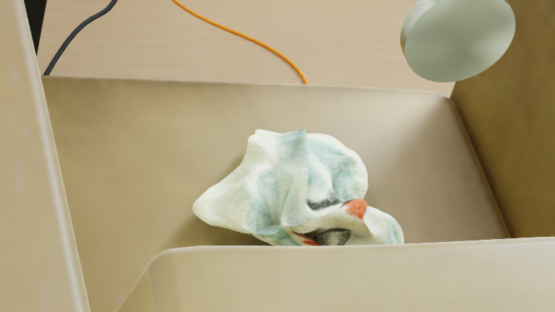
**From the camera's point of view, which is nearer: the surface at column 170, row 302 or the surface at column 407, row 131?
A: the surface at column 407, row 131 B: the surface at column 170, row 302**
B

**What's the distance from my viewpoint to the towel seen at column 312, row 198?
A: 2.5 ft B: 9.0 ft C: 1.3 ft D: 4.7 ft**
D

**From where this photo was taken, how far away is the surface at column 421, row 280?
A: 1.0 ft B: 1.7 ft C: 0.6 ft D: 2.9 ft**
D

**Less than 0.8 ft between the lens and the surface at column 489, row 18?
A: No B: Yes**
A

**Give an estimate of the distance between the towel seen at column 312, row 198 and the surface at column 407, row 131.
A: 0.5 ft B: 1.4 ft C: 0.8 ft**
C

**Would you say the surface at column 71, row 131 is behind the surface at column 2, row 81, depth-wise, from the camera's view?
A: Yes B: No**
A

